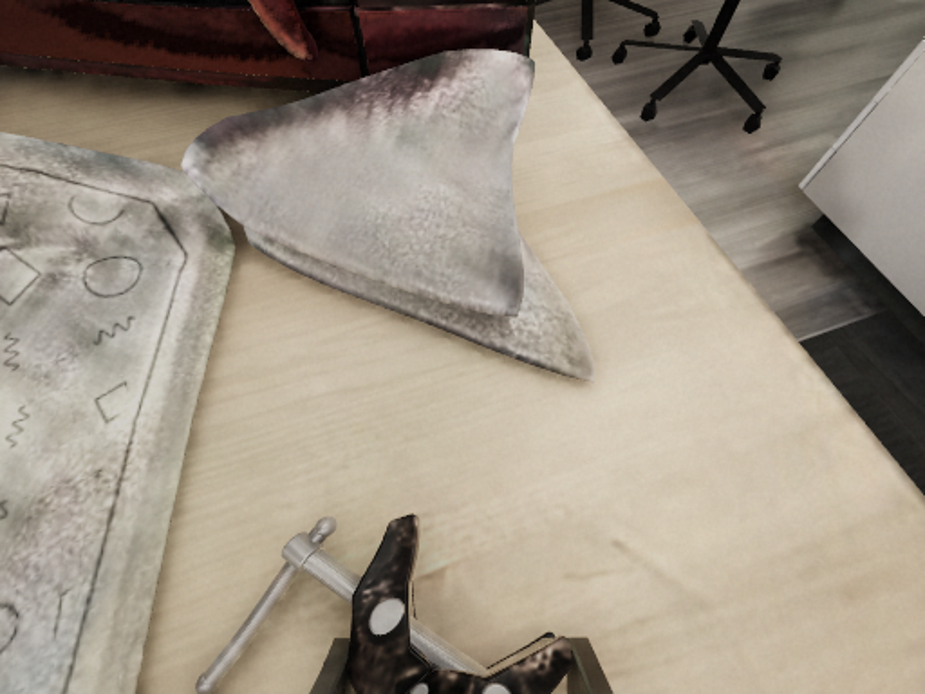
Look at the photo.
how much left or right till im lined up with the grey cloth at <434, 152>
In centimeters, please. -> left 1.5 centimeters
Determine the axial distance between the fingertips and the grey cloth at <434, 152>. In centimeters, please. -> 7.4 centimeters
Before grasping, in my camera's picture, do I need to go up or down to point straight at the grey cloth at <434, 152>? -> up
